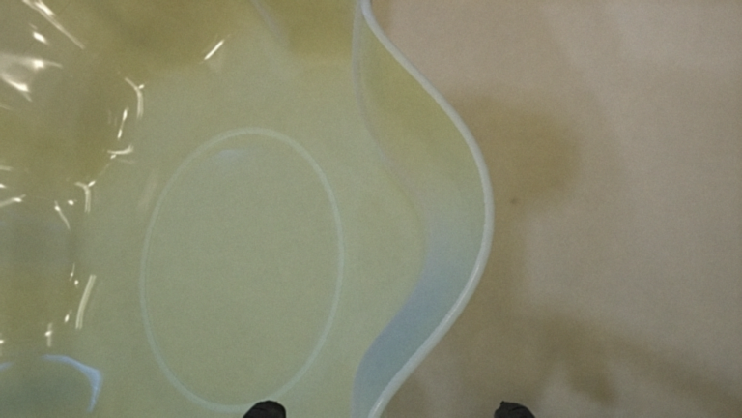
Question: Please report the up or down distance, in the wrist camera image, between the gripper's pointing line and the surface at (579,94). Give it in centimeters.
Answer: 6.0 centimetres up.

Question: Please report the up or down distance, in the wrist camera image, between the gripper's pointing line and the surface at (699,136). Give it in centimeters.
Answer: 5.2 centimetres up.

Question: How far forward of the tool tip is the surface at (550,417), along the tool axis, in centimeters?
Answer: 2.5 centimetres.

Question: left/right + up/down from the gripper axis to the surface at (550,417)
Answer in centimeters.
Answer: 3.7 centimetres right, then 1.0 centimetres down.

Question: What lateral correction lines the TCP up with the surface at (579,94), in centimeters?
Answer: 4.6 centimetres right.

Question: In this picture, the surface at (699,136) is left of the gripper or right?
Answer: Right.

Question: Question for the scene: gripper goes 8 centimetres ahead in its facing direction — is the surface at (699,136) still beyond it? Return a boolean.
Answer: False

